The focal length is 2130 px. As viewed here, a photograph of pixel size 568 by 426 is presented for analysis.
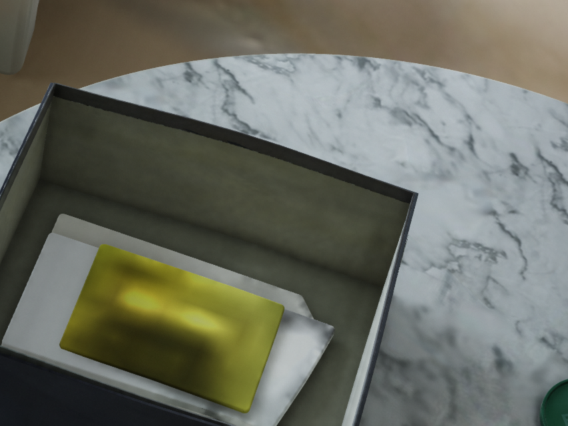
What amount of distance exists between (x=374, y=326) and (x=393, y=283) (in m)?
0.049

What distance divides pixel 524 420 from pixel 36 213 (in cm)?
42.9

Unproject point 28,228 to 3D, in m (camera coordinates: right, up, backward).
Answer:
(-0.206, -0.013, -1.721)

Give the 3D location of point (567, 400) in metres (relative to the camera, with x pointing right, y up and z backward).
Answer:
(0.229, -0.152, -1.718)

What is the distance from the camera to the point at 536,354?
1748 millimetres

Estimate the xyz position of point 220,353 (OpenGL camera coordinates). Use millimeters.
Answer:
(-50, -109, -1652)

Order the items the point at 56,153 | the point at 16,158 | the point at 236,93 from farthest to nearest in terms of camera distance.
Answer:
the point at 236,93
the point at 56,153
the point at 16,158

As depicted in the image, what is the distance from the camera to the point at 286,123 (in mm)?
1857

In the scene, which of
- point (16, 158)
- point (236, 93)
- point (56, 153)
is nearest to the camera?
point (16, 158)

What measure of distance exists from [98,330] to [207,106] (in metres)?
0.285

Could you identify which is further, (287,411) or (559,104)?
(559,104)

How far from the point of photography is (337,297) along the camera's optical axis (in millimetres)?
1739

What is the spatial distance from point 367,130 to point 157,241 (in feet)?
0.790

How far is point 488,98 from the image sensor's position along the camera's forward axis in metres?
1.926

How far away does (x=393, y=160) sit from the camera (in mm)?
1854

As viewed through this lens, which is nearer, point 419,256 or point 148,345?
point 148,345

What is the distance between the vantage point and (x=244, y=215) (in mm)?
1738

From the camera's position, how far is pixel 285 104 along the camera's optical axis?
6.139 feet

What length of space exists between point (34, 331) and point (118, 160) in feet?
0.555

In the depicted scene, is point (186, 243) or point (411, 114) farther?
point (411, 114)

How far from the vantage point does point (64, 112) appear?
66.80 inches

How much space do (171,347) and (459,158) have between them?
363 millimetres

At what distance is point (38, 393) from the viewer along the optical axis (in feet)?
5.025
